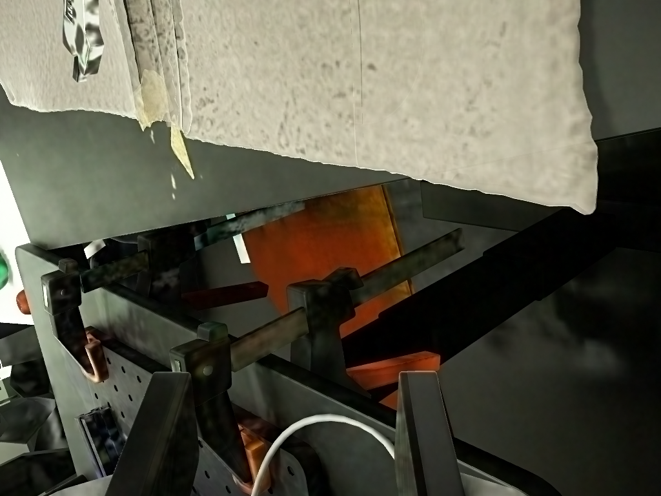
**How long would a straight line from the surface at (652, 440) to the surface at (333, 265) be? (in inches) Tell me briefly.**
roughly 28.8 inches

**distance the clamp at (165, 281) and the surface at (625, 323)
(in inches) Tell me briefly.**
Close to 30.4 inches.

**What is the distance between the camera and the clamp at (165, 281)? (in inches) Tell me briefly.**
It's about 22.0 inches away.

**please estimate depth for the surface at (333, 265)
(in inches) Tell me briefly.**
It's 59.3 inches away.

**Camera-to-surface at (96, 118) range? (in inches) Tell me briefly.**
I'd say 18.5 inches.

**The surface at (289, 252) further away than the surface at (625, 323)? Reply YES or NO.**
YES.

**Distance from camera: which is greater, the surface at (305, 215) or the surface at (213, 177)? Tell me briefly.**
The surface at (305, 215) is more distant.

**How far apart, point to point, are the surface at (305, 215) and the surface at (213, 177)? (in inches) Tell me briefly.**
Roughly 45.1 inches in a straight line.

